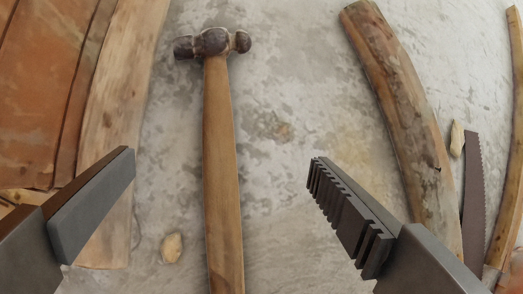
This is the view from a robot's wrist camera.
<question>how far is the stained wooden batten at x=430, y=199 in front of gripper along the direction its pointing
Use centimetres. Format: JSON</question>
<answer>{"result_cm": 10.7}</answer>
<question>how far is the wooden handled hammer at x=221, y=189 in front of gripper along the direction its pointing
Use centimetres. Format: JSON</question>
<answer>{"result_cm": 11.5}</answer>
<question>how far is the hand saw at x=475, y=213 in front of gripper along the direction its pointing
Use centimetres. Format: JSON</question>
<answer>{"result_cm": 12.3}</answer>
